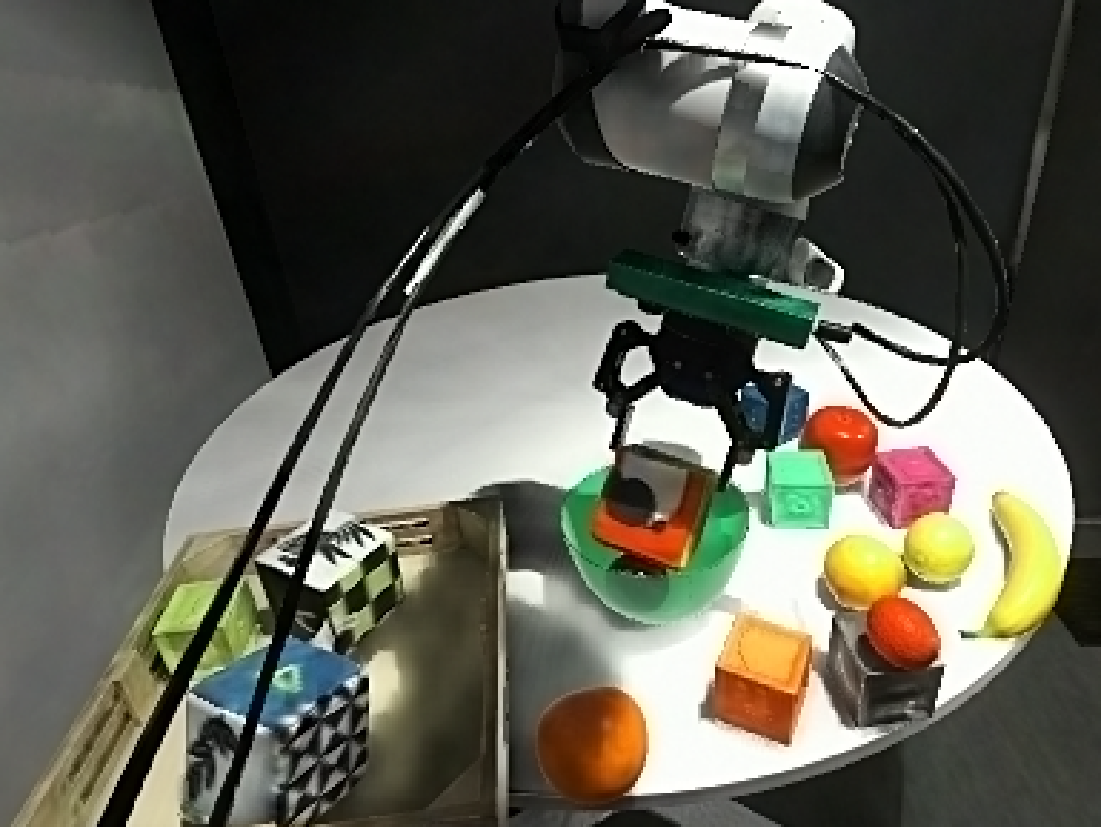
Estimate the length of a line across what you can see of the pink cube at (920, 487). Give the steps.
True span ~ 7.5 cm
Edges: (869, 487), (954, 487)
Apparent span = 954 - 869 = 85 px
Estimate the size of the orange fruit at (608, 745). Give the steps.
True span ~ 7.0 cm
Edges: (535, 745), (649, 745)
Apparent span = 649 - 535 = 114 px
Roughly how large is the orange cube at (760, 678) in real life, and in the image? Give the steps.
True span ~ 7.4 cm
Edges: (745, 729), (778, 624)
Apparent span = sqrt((778 - 745)**2 + (729 - 624)**2) = 110 px
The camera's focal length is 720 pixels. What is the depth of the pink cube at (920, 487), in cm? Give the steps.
Distance from the camera = focal length * true span / apparent span = 720 * 7.5 / 85 = 63.5 cm
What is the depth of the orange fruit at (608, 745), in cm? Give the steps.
Distance from the camera = focal length * true span / apparent span = 720 * 7.0 / 114 = 44.2 cm
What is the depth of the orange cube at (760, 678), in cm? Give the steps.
Distance from the camera = focal length * true span / apparent span = 720 * 7.4 / 110 = 48.4 cm
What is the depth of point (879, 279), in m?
1.475
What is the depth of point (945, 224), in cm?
141.6
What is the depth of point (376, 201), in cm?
145.6
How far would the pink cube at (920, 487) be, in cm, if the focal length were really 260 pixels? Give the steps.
Distance from the camera = focal length * true span / apparent span = 260 * 7.5 / 85 = 22.9 cm
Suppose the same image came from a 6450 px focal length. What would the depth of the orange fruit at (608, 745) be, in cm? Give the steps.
Distance from the camera = focal length * true span / apparent span = 6450 * 7.0 / 114 = 396.1 cm
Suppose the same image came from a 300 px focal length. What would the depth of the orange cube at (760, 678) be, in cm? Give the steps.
Distance from the camera = focal length * true span / apparent span = 300 * 7.4 / 110 = 20.2 cm
